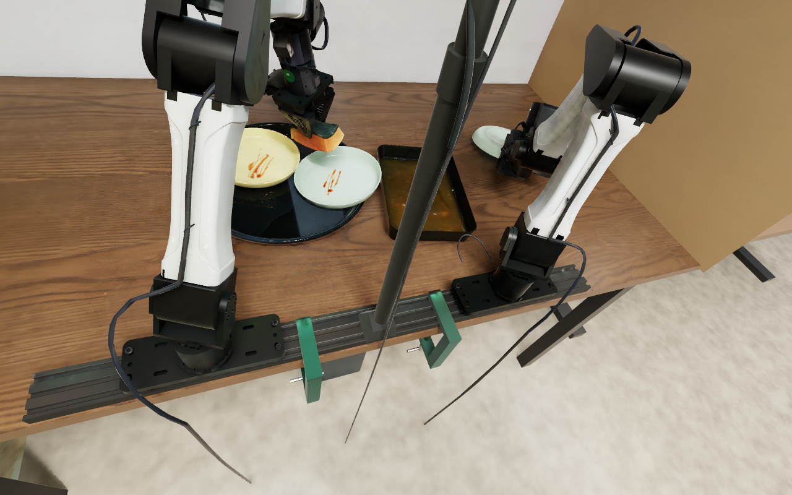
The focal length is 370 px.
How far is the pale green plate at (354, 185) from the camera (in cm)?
79.6
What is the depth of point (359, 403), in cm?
124.7
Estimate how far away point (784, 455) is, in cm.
143.2
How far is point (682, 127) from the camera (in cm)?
86.3
